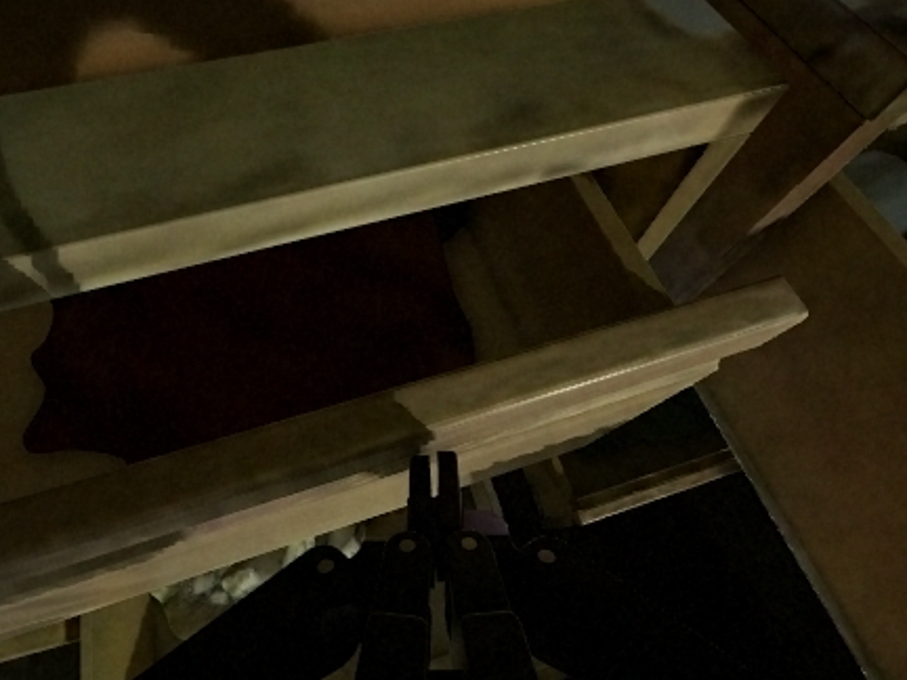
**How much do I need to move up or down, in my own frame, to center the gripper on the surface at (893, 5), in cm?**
up: 15.9 cm

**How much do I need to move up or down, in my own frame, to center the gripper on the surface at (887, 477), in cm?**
down: 4.0 cm

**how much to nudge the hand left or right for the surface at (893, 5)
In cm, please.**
right: 17.3 cm

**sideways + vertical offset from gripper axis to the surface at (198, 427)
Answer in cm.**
left: 14.3 cm and down: 3.9 cm

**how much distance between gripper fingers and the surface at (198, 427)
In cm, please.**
18.0 cm

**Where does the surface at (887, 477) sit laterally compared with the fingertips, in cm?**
right: 23.3 cm

